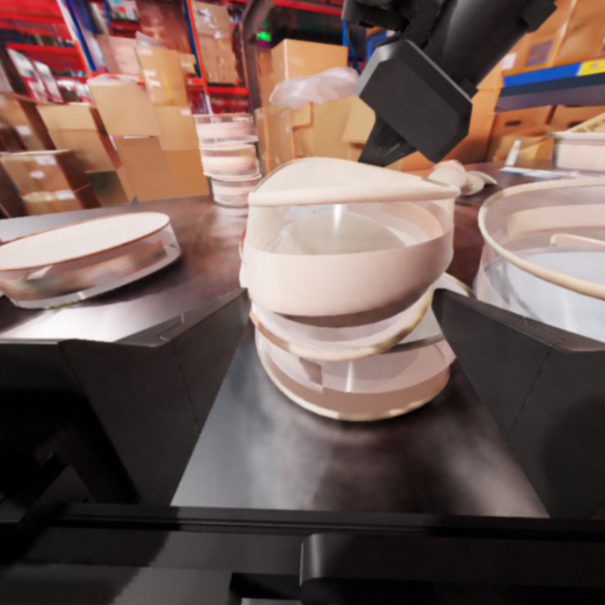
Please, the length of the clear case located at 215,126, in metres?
About 0.135 metres, I think.
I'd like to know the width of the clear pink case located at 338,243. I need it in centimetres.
Probably around 9.3 centimetres.
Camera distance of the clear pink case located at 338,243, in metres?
Estimated at 0.080 metres.
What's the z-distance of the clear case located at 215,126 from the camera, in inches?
I'd estimate 19.3 inches.
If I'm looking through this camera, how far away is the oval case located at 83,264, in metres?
Close to 0.225 metres.
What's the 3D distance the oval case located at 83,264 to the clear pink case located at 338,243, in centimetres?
roughly 27.4 centimetres
